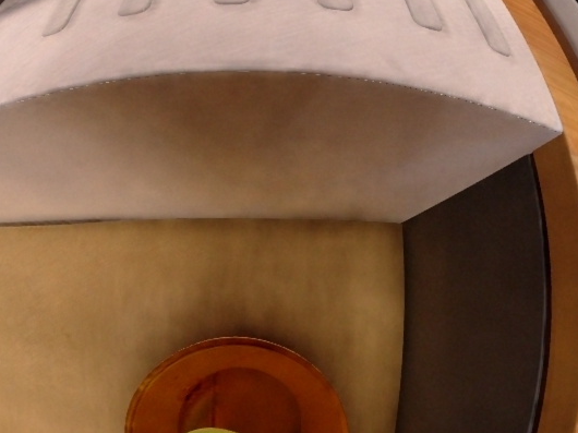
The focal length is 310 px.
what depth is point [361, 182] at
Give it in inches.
3.5 inches
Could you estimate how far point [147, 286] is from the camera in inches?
4.8 inches
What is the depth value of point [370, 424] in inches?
4.4 inches
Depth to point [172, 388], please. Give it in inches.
3.9 inches
